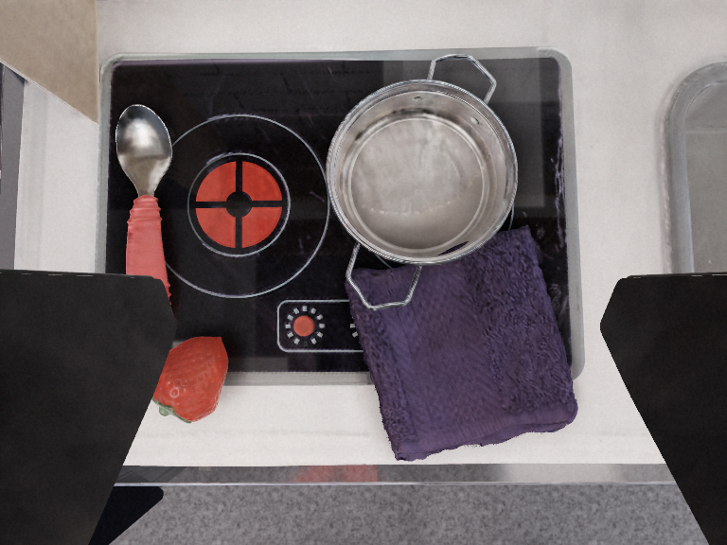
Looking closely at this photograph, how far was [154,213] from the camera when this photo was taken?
11.90 inches

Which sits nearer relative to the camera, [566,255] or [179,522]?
[566,255]

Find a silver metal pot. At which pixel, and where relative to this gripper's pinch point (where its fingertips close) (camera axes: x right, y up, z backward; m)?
(456, 158), offset (0.050, 0.071, -0.220)

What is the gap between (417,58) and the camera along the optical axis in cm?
31.7

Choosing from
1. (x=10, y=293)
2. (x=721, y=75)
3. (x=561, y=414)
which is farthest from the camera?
(x=721, y=75)

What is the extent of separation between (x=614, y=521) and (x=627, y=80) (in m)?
0.843

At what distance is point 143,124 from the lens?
1.022 feet

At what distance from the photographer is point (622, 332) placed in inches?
3.35

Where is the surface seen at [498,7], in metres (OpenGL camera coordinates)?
(0.081, 0.160, -0.323)

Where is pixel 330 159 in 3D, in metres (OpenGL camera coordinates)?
(-0.017, 0.059, -0.282)

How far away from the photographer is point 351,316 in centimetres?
30.5

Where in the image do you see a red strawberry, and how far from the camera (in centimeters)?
(203,377), 27.2 centimeters

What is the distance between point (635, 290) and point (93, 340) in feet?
0.248

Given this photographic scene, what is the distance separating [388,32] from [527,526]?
86.5 centimetres

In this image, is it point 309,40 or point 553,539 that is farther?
point 553,539

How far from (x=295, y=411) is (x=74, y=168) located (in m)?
0.195

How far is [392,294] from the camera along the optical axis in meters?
0.295

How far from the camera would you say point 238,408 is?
12.08 inches

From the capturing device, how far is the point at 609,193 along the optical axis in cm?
31.2
